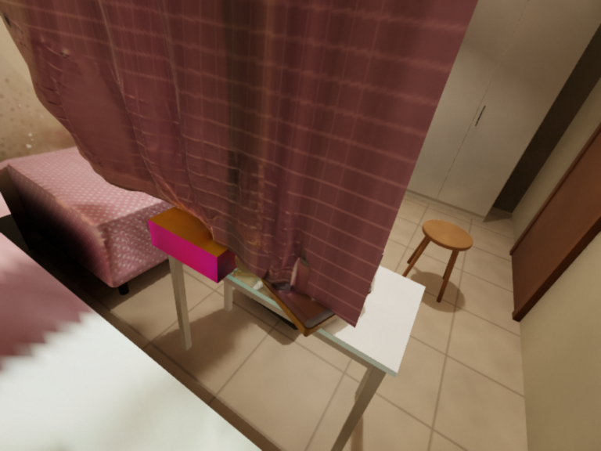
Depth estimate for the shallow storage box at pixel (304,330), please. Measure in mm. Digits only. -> 784
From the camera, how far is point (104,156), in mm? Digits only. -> 1075
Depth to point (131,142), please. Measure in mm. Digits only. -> 1028
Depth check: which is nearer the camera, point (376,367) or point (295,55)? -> point (295,55)
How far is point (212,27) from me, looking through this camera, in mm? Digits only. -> 604
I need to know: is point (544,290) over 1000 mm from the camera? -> Yep
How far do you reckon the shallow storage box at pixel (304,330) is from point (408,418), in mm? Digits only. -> 990
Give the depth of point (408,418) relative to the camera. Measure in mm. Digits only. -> 1373
